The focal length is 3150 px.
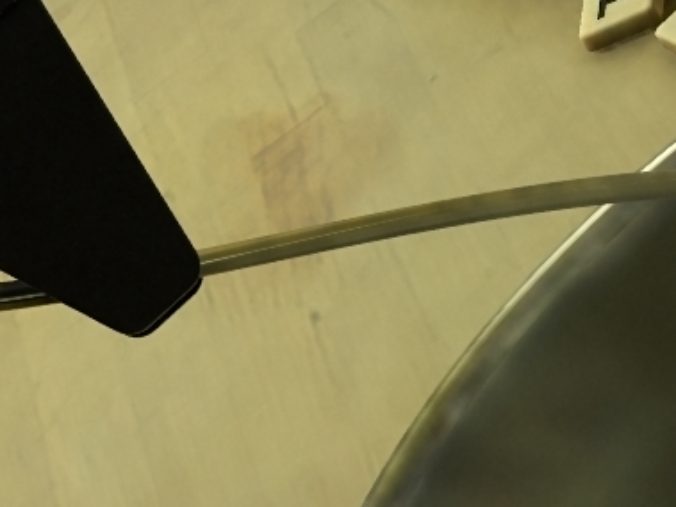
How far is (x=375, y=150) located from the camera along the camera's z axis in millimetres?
734

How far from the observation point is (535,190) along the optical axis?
0.338 metres

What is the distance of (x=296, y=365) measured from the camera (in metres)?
0.689

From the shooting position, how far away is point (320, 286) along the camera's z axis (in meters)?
0.706

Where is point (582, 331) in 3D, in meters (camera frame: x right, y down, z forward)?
(0.034, 0.011, 0.443)

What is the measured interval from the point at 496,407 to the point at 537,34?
0.301 m

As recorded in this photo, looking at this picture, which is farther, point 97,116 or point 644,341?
point 644,341

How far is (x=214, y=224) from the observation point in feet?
2.469

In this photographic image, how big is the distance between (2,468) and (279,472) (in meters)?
0.093

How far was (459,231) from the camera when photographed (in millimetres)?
689

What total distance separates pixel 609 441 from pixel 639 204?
0.112 feet

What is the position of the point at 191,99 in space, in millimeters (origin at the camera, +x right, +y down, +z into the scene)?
(-37, -39, 804)

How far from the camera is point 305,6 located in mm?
804

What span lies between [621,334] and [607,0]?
273mm

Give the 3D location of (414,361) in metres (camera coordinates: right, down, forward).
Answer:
(0.016, 0.023, 0.663)

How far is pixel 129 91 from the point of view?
32.57 inches

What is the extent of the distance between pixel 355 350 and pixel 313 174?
75 millimetres

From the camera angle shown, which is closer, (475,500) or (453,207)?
(453,207)

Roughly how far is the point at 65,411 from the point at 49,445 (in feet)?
0.034

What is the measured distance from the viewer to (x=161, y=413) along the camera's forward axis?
0.707 metres
